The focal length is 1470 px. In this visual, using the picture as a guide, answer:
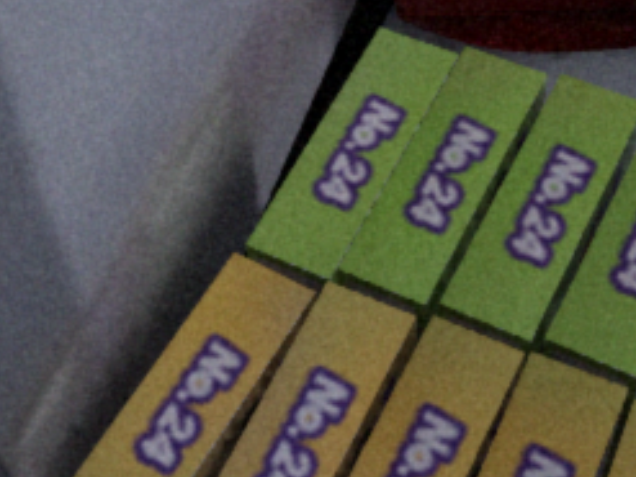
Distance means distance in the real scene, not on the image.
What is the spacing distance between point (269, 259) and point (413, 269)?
0.03 metres

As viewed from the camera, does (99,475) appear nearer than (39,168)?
No

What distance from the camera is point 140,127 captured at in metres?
0.30

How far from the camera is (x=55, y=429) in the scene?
304 mm

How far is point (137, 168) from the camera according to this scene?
1.013 feet

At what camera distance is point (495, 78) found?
32.7 centimetres

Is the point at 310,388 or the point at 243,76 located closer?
the point at 310,388

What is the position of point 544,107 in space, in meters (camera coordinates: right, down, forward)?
(0.050, -0.029, 0.323)

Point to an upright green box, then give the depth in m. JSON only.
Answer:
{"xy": [356, 148], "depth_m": 0.319}

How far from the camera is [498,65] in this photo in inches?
12.96

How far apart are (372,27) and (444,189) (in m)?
1.11

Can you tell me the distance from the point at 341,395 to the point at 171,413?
0.110 ft

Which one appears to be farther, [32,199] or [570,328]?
[570,328]

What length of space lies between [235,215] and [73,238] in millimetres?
109

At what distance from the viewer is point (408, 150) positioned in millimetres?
318

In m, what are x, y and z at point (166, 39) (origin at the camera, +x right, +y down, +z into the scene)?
(-0.032, -0.041, 0.304)

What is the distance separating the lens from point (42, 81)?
25.1 cm

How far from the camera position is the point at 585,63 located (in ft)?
1.44
